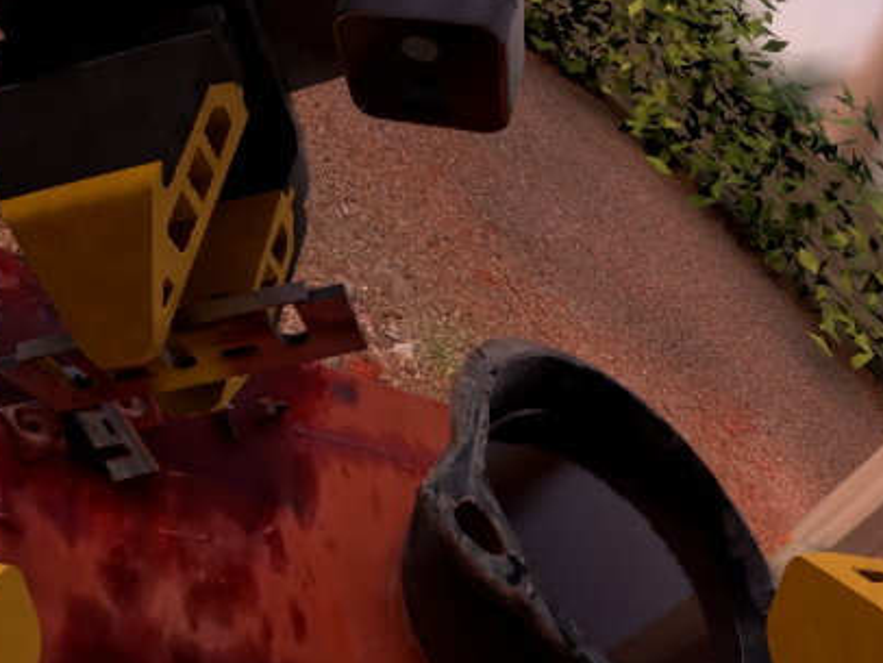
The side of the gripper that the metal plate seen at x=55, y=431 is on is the left.
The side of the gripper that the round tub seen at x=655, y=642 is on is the right.
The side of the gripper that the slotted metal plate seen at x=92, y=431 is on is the left.
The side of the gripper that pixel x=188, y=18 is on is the left.
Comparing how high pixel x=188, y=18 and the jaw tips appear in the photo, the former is higher.
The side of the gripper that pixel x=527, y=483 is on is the right.
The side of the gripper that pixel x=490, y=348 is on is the right.
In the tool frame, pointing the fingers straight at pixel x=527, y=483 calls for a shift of 7.3 cm to the right and 17.5 cm down.
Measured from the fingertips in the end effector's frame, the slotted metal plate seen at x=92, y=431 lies 12.7 cm to the left, 11.5 cm down and 21.0 cm forward.
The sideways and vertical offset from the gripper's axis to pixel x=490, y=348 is 5.2 cm to the right and 10.8 cm down.
